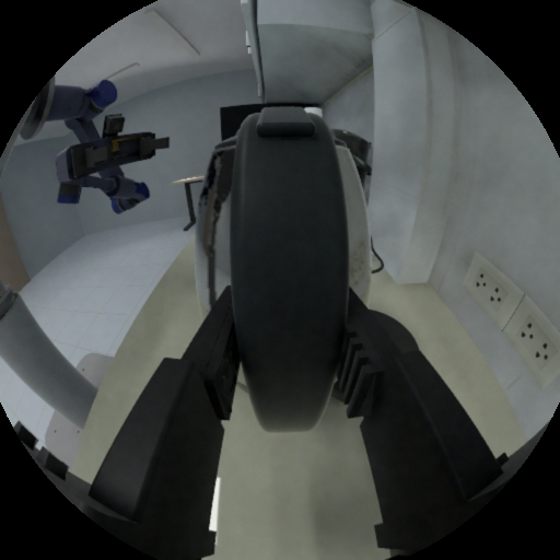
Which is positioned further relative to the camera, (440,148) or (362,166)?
(362,166)

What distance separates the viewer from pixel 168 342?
27.7 cm

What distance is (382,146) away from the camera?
37.1cm

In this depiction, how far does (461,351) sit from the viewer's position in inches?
9.20

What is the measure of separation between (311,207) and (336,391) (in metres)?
0.218

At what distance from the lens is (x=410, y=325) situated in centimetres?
29.4

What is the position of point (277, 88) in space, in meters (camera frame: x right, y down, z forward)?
(-0.013, -0.899, 0.695)

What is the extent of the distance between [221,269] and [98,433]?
0.275 metres

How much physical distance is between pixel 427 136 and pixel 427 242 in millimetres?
201

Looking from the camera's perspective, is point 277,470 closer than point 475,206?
Yes

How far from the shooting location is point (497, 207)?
181 mm

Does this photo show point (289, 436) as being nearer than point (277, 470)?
No

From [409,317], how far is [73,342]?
80.36 inches

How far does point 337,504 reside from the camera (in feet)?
0.352

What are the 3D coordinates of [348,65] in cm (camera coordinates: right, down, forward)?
(22.4, -70.5, 40.3)

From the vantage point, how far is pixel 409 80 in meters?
0.201

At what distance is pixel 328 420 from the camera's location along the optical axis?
0.187 meters
